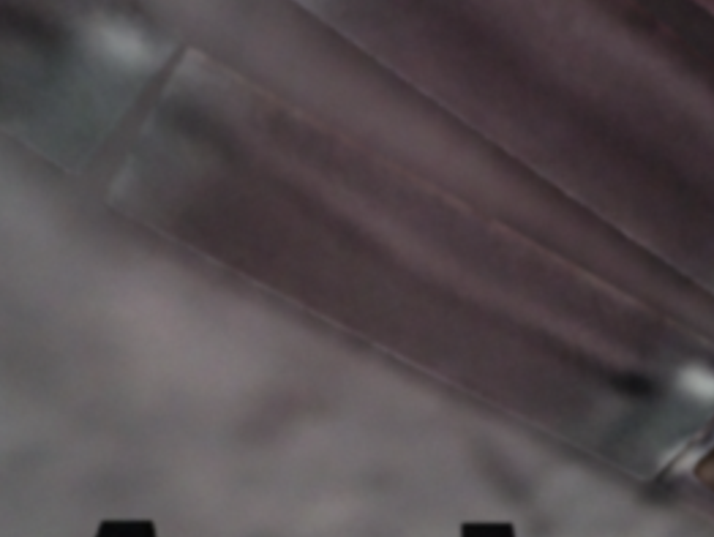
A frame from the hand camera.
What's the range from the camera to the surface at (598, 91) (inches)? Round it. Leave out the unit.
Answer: 4
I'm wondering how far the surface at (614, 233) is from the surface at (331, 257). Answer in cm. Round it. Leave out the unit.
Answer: 3
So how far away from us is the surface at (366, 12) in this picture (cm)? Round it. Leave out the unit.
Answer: 10
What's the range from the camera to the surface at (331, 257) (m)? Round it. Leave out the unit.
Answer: 0.12
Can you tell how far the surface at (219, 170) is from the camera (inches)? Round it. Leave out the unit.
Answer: 4
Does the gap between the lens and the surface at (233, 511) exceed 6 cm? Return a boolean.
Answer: true
